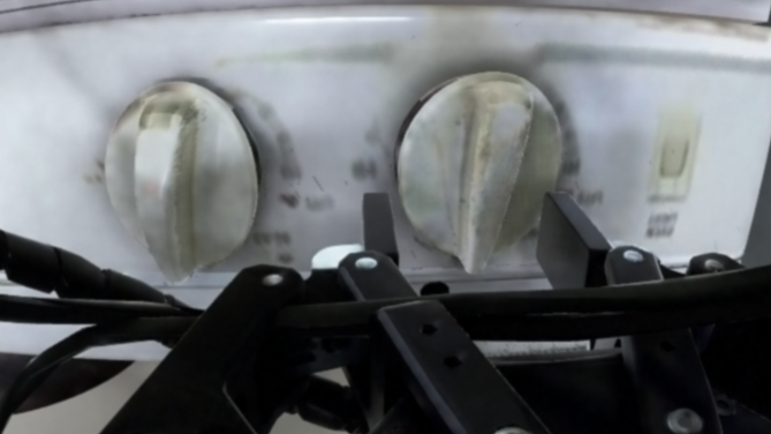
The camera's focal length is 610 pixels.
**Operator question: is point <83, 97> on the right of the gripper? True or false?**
false

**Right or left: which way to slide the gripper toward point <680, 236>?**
right

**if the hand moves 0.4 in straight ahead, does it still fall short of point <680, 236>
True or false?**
true

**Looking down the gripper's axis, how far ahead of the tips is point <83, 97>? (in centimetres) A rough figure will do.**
about 2 cm

